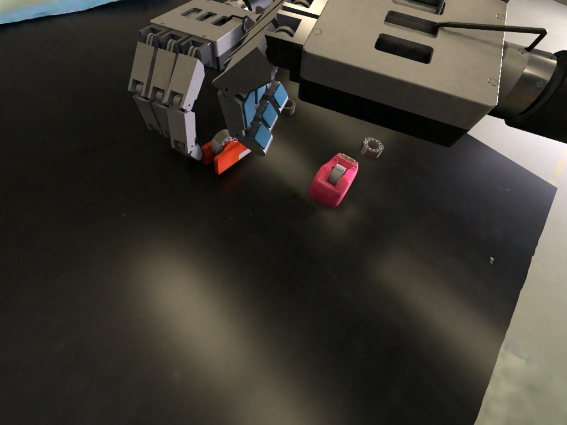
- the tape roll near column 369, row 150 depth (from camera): 47.8 centimeters.
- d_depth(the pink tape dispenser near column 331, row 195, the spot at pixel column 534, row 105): 22.9 centimeters.
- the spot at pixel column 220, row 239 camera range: 35.9 centimeters.
